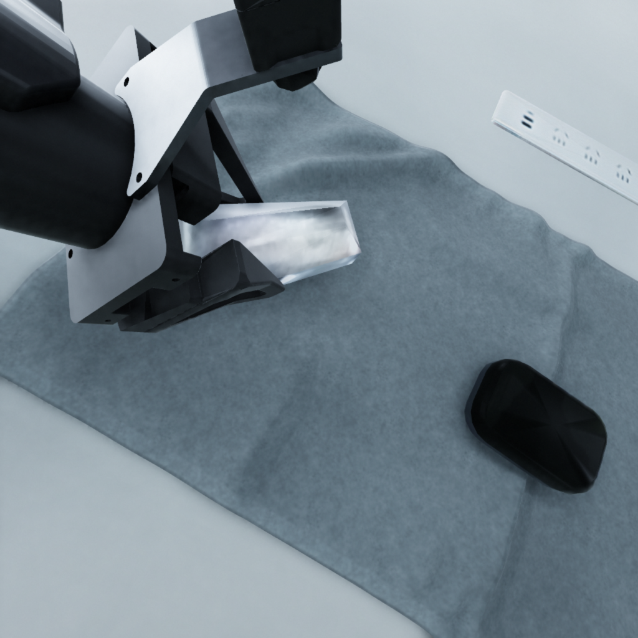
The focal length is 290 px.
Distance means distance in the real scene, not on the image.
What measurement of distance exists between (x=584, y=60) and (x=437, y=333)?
452mm

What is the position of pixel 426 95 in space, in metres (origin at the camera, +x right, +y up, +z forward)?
(0.116, 0.241, 0.310)

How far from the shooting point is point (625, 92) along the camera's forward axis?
37.2cm

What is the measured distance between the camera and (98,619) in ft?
0.526

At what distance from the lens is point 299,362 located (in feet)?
0.680

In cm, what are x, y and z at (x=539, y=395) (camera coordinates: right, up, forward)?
(15.3, -5.3, 20.0)

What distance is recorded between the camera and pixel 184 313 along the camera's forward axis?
12.5 cm

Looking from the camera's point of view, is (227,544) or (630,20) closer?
(227,544)

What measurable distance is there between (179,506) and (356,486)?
114 millimetres

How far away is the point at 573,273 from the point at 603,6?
46.9 cm

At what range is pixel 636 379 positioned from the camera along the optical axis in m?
0.255

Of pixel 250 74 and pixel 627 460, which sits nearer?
pixel 250 74

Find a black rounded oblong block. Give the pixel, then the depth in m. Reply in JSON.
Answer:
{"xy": [559, 436], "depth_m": 0.195}

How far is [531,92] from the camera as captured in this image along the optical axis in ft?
1.116

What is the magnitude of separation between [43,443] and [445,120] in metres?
0.436

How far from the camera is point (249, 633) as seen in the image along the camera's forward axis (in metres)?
0.170

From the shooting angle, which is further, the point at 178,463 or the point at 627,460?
the point at 627,460

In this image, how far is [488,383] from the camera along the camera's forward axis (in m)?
0.205
